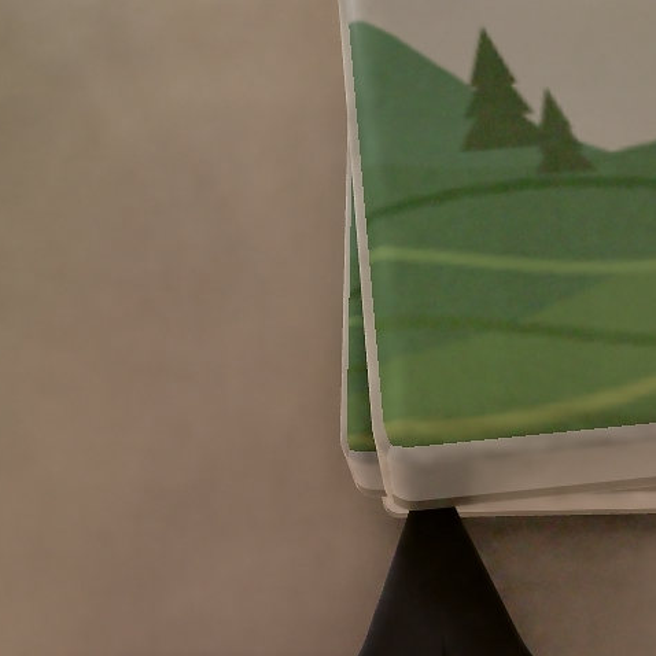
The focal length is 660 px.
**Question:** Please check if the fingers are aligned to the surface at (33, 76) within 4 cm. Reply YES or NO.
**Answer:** NO.

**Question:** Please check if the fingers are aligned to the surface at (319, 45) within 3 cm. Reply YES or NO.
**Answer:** NO.

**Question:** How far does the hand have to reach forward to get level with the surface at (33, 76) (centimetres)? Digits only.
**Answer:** 10.0

